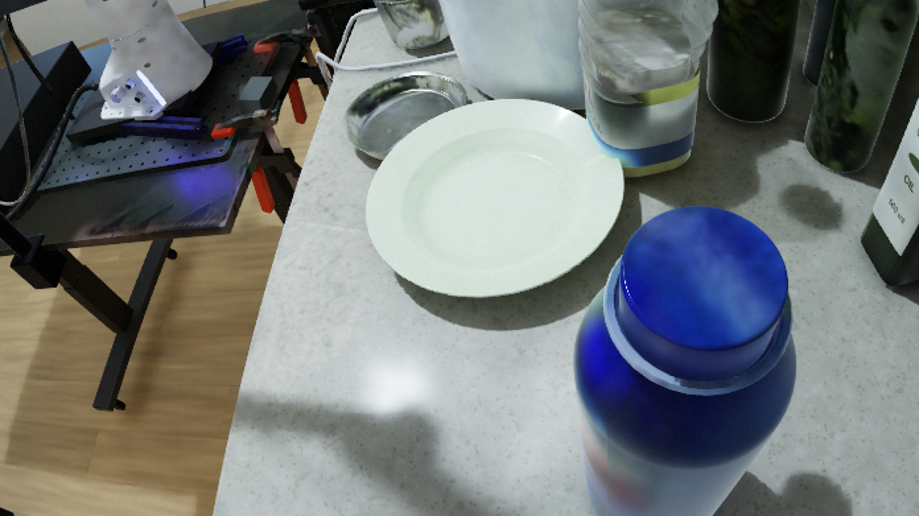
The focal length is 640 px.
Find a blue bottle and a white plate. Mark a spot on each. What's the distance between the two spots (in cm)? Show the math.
Blue bottle: at (676, 285), depth ≈ 21.1 cm
White plate: at (472, 203), depth ≈ 59.2 cm
Offset in the image plane ≈ 13.2 cm
Depth offset = 59.2 − 21.1 = 38.1 cm
Straight-line distance = √(offset in the image plane² + depth offset²) = √(13.2² + 38.1²) = 40.3 cm
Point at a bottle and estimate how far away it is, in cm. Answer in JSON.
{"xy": [746, 21], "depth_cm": 49.9}
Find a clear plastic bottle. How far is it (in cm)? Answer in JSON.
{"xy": [631, 62], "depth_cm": 45.8}
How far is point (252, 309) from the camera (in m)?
1.74
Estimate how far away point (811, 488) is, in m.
0.42
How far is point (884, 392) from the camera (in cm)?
44.5
